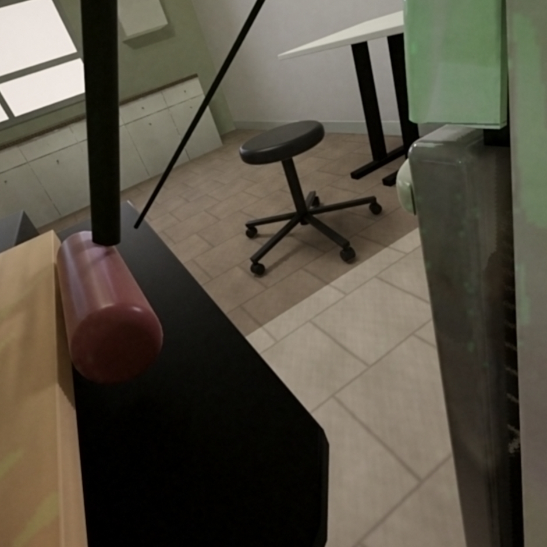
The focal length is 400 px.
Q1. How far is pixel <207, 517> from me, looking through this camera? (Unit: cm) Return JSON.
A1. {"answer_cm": 27.7}

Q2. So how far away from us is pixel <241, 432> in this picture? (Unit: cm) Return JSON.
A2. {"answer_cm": 32.5}

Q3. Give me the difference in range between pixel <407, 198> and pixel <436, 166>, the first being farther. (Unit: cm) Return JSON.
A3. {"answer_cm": 2.8}

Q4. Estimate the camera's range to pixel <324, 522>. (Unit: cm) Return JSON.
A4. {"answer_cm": 26.6}

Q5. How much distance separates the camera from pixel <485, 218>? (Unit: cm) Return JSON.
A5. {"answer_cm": 18.4}

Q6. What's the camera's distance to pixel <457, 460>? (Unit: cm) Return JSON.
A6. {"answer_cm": 31.5}

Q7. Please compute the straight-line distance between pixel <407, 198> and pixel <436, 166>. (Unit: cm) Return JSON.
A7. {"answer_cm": 3.0}

